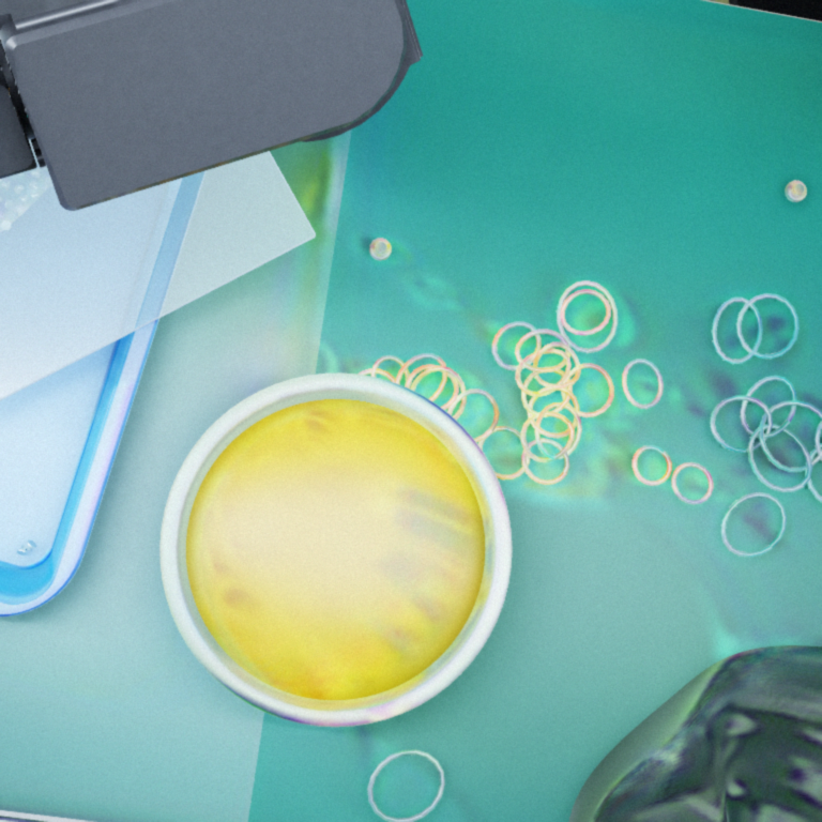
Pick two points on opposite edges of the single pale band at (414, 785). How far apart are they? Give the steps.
Physical size ≈ 4.6 cm
Opposite edges: (368, 785), (444, 785)
Size in pixels = 444 - 368 = 76 px
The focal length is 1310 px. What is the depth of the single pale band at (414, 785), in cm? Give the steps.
Depth = focal length × physical size / size in pixels = 1310 × 4.6 / 76 = 79.3 cm
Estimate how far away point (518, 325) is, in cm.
82.7
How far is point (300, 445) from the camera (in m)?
0.75
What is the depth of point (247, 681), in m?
0.73
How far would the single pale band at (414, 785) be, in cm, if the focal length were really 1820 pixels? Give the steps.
Depth = focal length × physical size / size in pixels = 1820 × 4.6 / 76 = 110.2 cm
